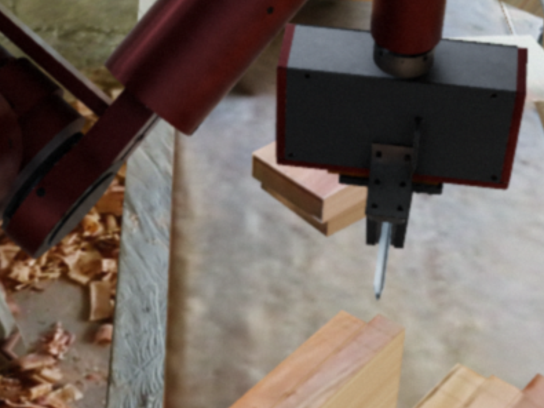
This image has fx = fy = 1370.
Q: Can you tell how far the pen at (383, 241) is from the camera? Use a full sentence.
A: From the viewpoint of this photo, the pen at (383, 241) is 36 inches away.
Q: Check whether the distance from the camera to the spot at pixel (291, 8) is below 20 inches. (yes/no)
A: no
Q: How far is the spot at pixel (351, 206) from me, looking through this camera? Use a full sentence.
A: The spot at pixel (351, 206) is at a depth of 40 inches.
